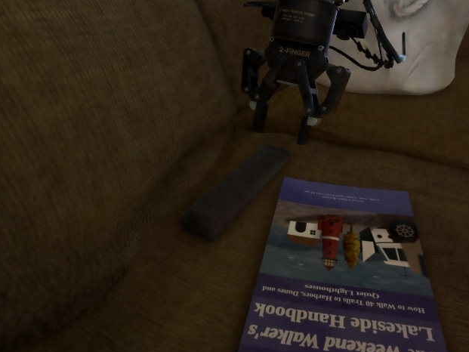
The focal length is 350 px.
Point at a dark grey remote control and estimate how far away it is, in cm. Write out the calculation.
Position in the image: (242, 180)
Endpoints: (224, 178), (248, 203)
Size in pixels = √((248 − 224)² + (203 − 178)²) = 35 px
Real size ≈ 4.4 cm
Distance = focal length × real size ÷ size in pixels = 350 × 4.4 ÷ 35 = 44.0 cm
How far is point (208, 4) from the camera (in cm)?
56.2
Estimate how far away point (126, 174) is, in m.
0.292
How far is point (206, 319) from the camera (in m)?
0.291
